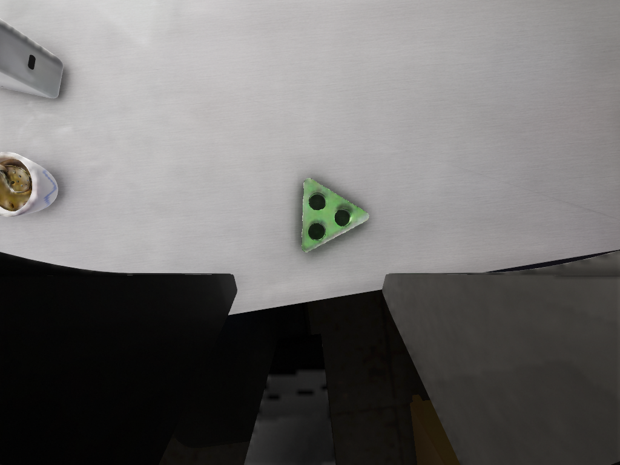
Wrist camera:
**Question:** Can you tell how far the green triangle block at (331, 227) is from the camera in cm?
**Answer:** 15.2

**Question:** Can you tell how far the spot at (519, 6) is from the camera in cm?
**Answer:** 15.6

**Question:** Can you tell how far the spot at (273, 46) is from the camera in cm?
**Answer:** 15.6

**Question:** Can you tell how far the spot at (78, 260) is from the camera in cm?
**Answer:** 16.0

